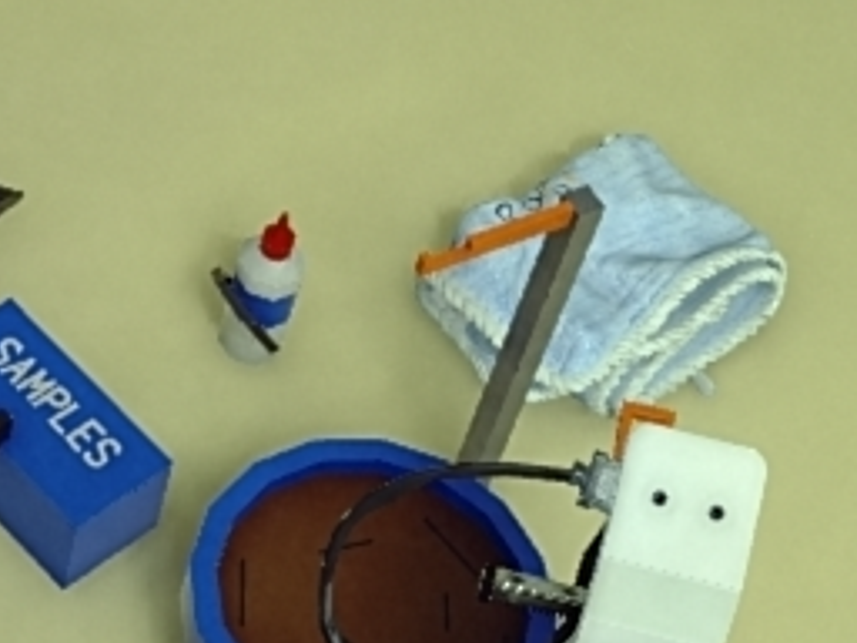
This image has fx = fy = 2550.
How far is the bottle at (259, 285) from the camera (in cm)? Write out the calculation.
Real span ~ 4.4 cm
Endpoints: (211, 272), (297, 297)
Span in the image = sqrt((297 - 211)**2 + (297 - 272)**2) = 90 px
Depth = focal length * real span / span in the image = 2550 * 4.4 / 90 = 124.7 cm
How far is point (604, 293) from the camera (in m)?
1.297
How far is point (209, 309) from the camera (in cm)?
128.5
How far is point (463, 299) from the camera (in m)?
1.271
